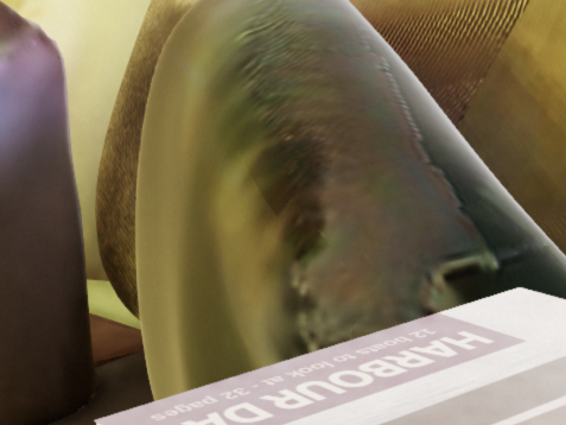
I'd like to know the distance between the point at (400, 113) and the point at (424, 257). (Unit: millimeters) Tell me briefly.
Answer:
85 millimetres or so.
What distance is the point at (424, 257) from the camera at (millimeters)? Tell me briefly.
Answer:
I'd say 504 millimetres.
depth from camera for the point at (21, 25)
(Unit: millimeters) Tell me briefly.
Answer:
Estimated at 945 millimetres.
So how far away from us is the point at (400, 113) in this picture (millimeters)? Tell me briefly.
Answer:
It's about 567 millimetres away.
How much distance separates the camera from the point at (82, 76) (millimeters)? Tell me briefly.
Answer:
It's 1163 millimetres away.
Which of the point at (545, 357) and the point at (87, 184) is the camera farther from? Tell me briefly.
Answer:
The more distant is the point at (87, 184).
